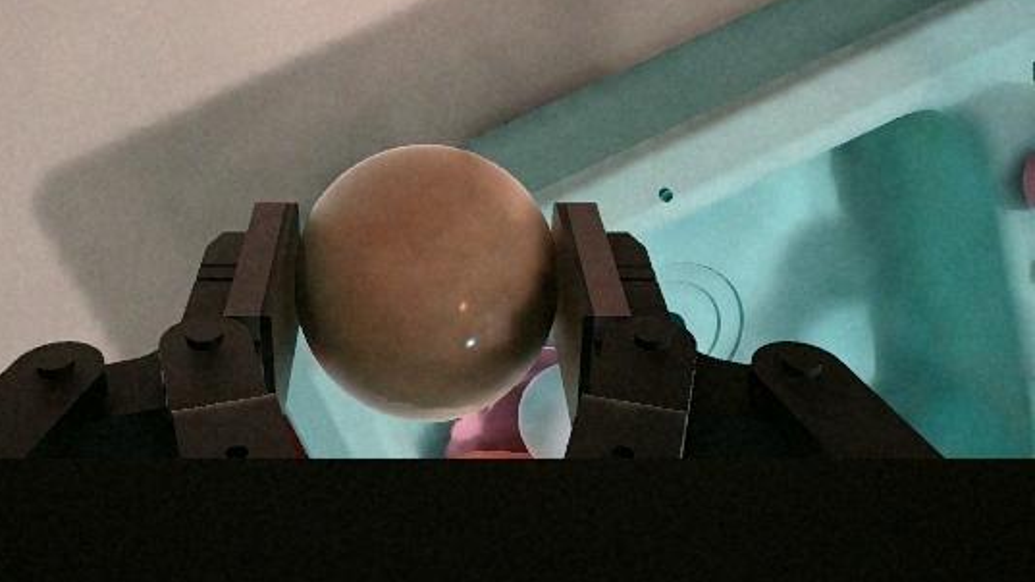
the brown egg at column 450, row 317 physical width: 1.6 in
